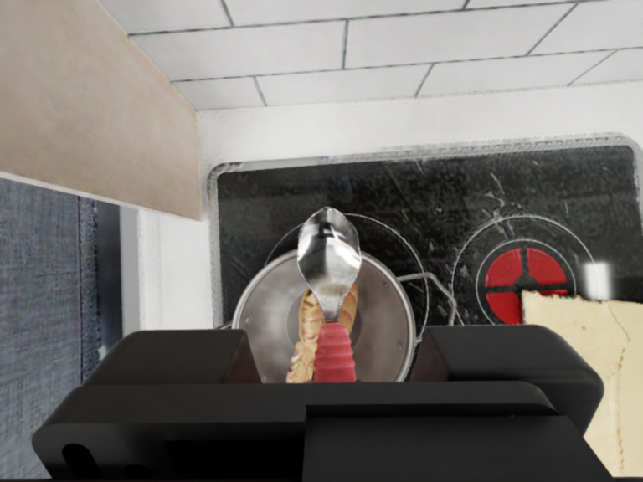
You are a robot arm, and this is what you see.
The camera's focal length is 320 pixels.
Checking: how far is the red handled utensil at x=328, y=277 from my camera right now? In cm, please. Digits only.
16.0
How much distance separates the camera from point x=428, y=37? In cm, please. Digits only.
15.3
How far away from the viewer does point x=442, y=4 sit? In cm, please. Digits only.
13.3
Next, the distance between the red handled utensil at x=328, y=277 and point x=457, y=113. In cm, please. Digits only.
14.1
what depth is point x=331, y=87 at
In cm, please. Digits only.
19.3
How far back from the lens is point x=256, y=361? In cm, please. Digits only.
18.5
